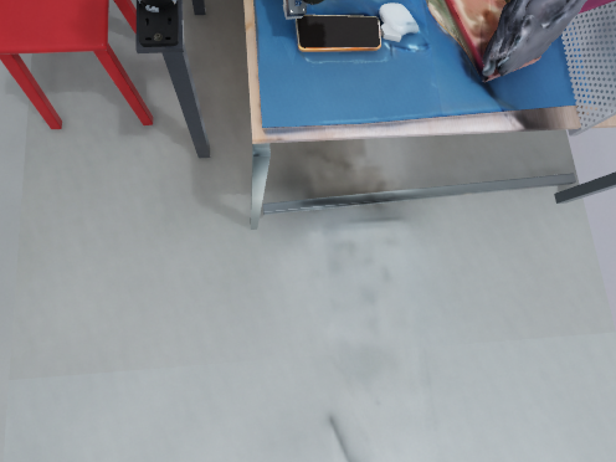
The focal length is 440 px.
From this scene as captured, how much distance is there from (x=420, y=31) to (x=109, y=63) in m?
0.895

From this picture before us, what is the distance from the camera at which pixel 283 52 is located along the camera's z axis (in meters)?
0.778

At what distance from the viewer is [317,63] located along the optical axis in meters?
0.783

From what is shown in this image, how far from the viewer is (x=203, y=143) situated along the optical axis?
1.459 m

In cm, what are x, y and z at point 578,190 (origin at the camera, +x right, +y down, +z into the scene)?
(95.8, -15.5, 165.2)

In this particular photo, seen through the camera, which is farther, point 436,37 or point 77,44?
point 77,44

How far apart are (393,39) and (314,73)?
164 mm

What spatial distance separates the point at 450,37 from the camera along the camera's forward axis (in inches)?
32.55

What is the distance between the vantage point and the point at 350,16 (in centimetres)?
79.3

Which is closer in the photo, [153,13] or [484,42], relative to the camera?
[153,13]

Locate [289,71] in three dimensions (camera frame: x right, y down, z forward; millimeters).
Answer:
(-33, -292, 773)

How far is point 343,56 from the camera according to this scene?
0.792 metres

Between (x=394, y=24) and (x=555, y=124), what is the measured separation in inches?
13.62

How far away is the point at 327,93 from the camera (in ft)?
2.546

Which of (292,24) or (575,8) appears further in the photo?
(292,24)

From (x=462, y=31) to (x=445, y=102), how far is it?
0.446ft

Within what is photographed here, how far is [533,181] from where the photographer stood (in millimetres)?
1662
